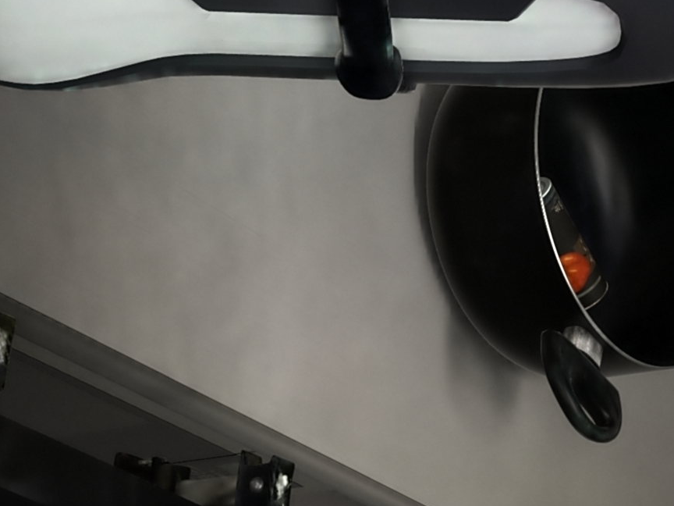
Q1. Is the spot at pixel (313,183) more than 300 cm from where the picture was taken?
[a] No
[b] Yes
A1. a

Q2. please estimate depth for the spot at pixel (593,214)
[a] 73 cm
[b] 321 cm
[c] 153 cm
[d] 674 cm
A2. c

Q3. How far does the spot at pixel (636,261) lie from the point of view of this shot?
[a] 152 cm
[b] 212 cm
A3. a

